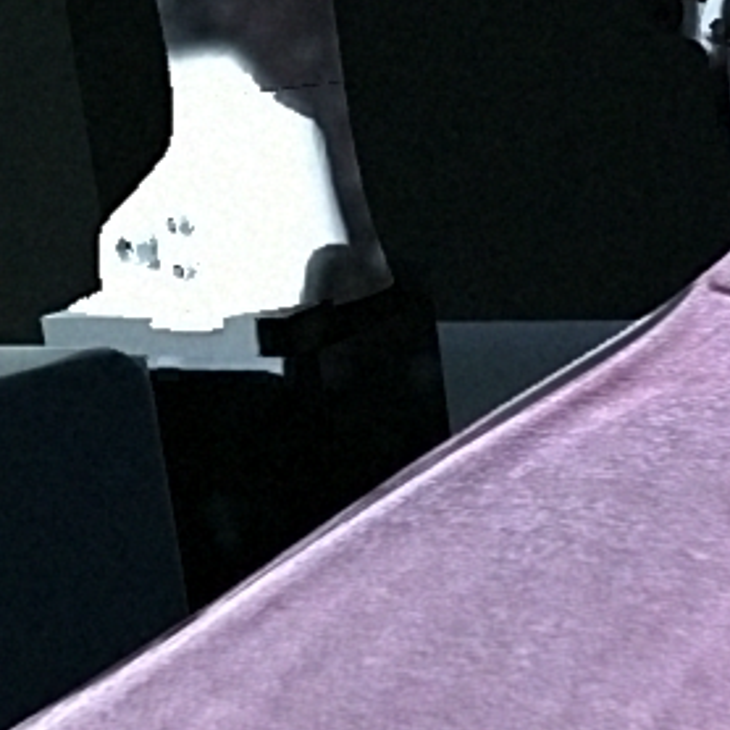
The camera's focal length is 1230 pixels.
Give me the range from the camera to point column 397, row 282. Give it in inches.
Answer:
That's 33.9 inches.
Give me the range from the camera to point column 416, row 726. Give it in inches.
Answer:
That's 12.8 inches.
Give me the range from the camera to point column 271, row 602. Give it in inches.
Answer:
That's 16.2 inches.
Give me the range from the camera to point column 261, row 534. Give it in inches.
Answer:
That's 33.0 inches.
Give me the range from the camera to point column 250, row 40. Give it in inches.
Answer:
That's 30.2 inches.
